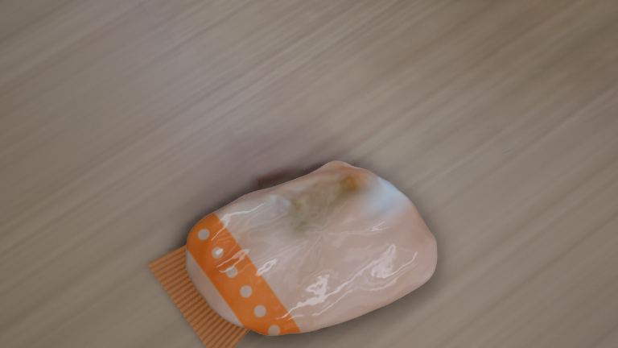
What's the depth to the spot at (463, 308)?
Along the camera's viewing axis, the spot at (463, 308) is 21.9 in out.

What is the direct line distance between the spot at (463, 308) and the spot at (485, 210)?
The Euclidean distance from the spot at (463, 308) to the spot at (485, 210) measures 2.5 in.

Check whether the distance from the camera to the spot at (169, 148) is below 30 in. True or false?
true

